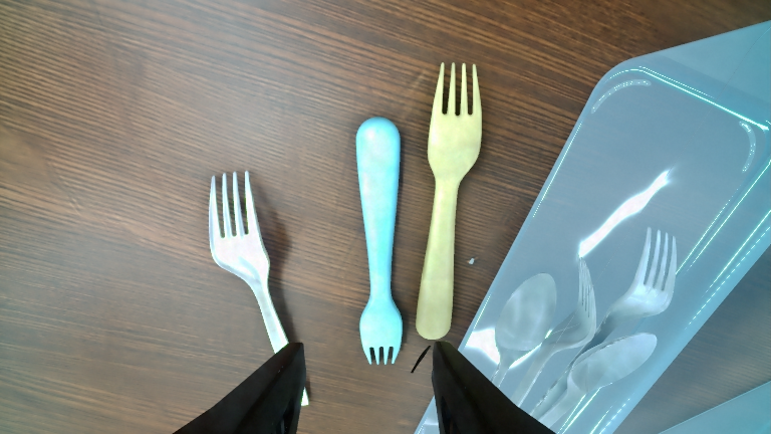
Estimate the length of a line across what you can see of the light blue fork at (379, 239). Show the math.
Actual span ≈ 13.3 cm
Endpoints: (377, 116), (381, 346)
Apparent span = √((381 - 377)² + (346 - 116)²) = 230 px
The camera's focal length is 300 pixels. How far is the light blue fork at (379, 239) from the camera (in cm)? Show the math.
Depth = focal length × actual span / apparent span = 300 × 13.3 / 230 = 17.3 cm
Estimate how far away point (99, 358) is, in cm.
19.6
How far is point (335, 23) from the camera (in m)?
0.137
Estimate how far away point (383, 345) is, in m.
0.186
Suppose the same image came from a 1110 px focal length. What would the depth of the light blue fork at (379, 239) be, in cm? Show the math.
Depth = focal length × actual span / apparent span = 1110 × 13.3 / 230 = 64.2 cm
